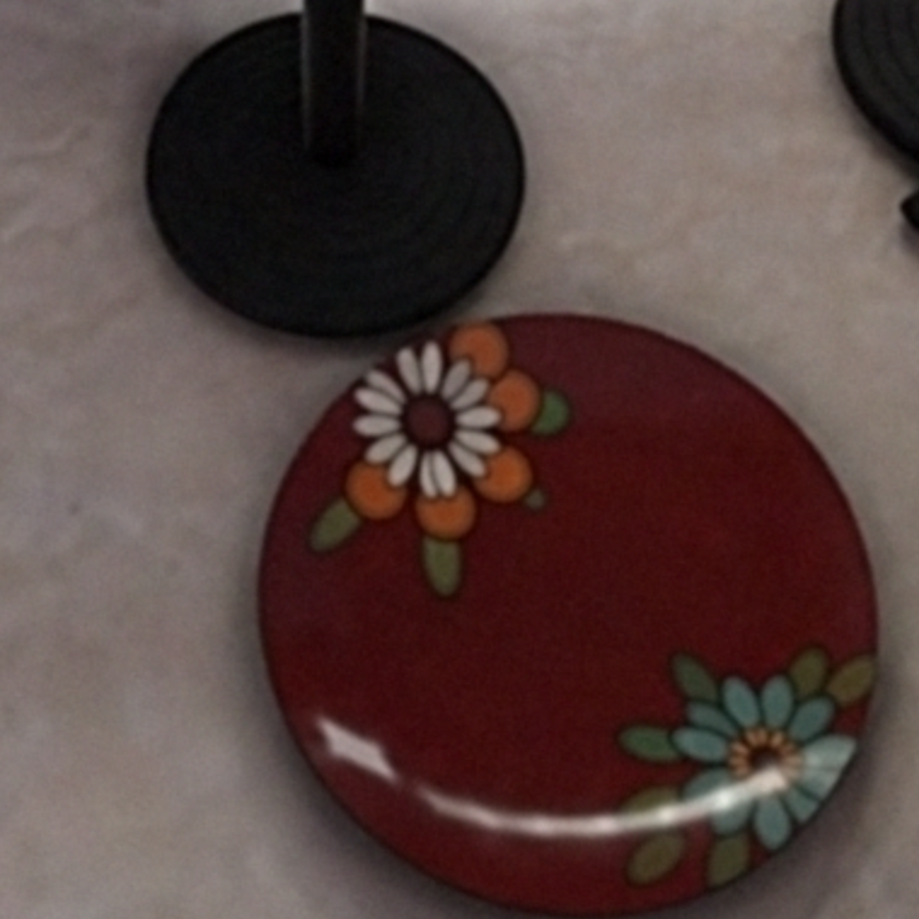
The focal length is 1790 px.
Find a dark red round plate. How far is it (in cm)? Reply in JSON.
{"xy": [487, 542], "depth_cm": 48.7}
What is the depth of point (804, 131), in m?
0.55
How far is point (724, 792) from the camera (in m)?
0.45
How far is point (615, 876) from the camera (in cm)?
43.6
